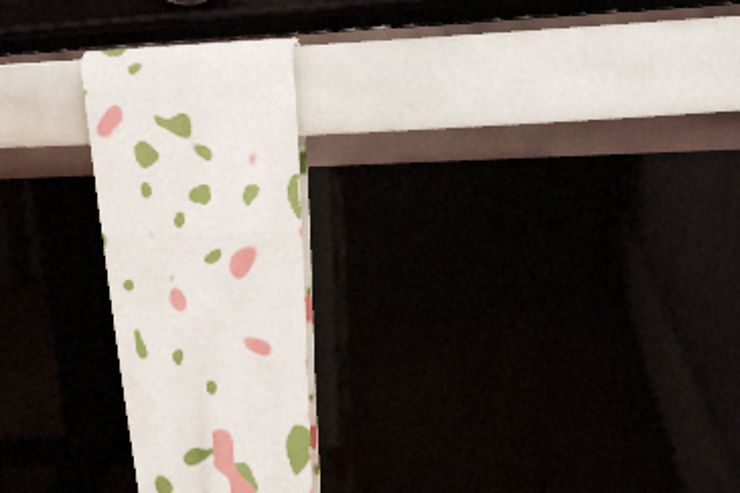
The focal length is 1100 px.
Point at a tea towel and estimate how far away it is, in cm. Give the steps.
Location: (159, 116)
Opposite edges: (117, 340), (311, 327)
Span in pixels = √((311 − 117)² + (340 − 327)²) = 194 px
Actual span ≈ 10.9 cm
Depth = focal length × actual span ÷ span in pixels = 1100 × 10.9 ÷ 194 = 61.8 cm
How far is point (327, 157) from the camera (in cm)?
62.0
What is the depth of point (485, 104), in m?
0.543
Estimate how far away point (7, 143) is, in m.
0.604
